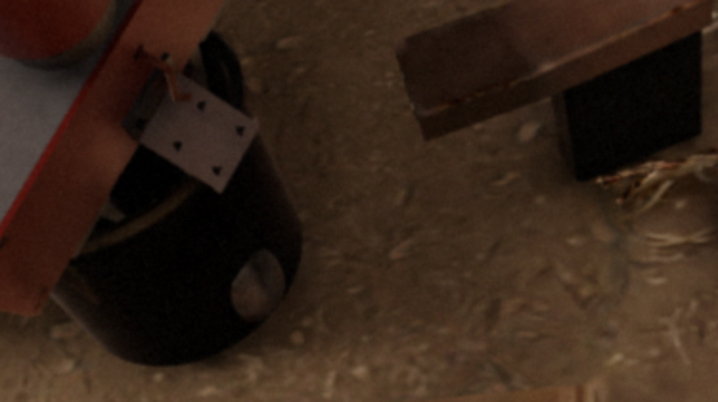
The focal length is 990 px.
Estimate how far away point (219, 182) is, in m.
0.34
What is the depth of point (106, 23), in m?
0.27
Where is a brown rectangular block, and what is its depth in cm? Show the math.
Position in the image: (584, 52)
Edges: (423, 138), (712, 21)
Apparent span = √((712 − 423)² + (138 − 21)²) = 312 px
Actual span ≈ 12.1 cm
Distance from the camera = focal length × actual span / apparent span = 990 × 12.1 / 312 = 38.4 cm
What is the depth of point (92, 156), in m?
0.30
